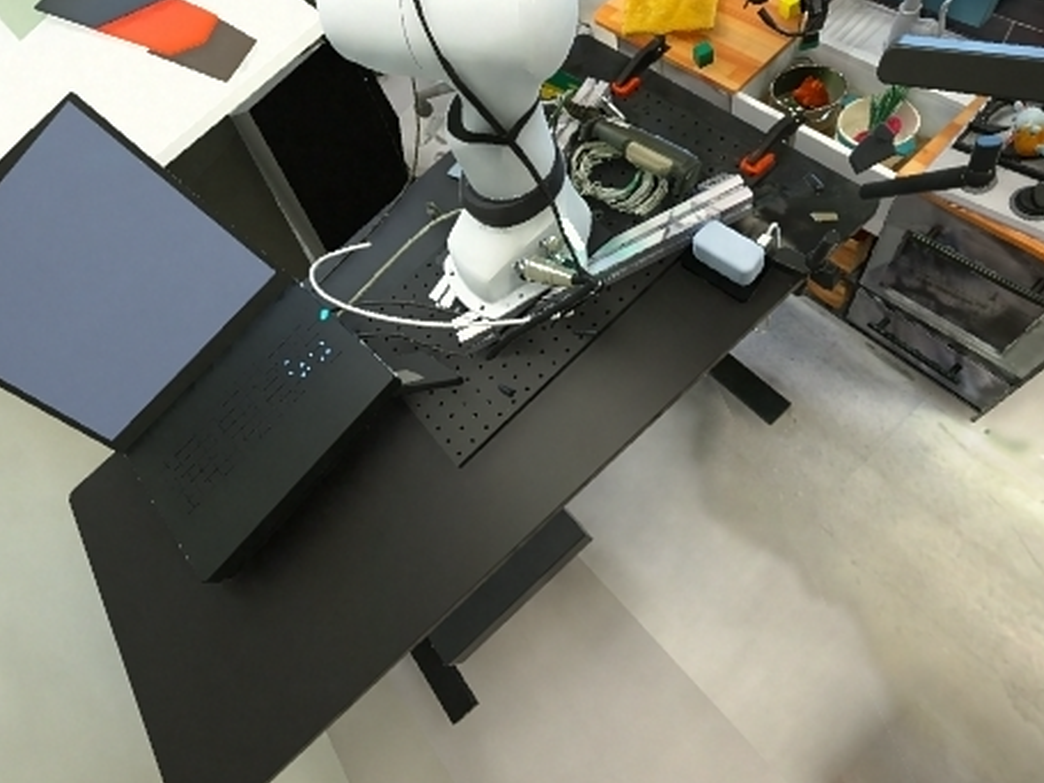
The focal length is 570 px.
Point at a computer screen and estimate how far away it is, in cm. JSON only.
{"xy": [187, 301], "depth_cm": 82.6}
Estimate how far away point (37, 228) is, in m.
0.73
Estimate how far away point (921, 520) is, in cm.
122.6
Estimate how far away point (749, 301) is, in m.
0.75
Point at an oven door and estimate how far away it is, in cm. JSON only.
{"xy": [889, 331], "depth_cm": 125.5}
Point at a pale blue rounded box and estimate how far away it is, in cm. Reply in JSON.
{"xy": [707, 249], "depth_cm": 73.7}
